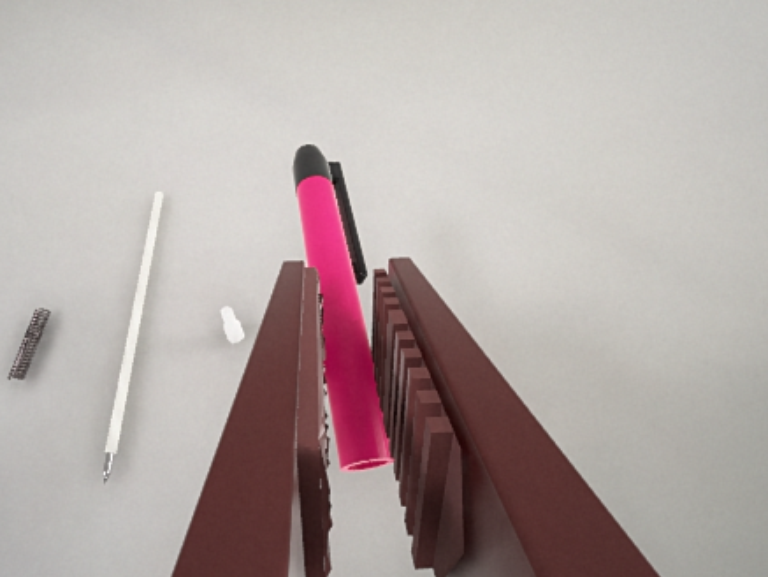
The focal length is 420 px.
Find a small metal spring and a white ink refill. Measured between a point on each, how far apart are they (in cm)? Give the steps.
Small metal spring: pixel (34, 331), depth ≈ 13.2 cm
White ink refill: pixel (155, 217), depth ≈ 15.8 cm
Offset in the image plane ≈ 5.0 cm
Depth offset = 15.8 - 13.2 = 2.6 cm
Straight-line distance = √(offset in the image plane² + depth offset²) = √(5.0² + 2.6²) = 5.6 cm
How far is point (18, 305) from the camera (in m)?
0.141
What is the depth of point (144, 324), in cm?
13.9
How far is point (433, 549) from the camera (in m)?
0.045
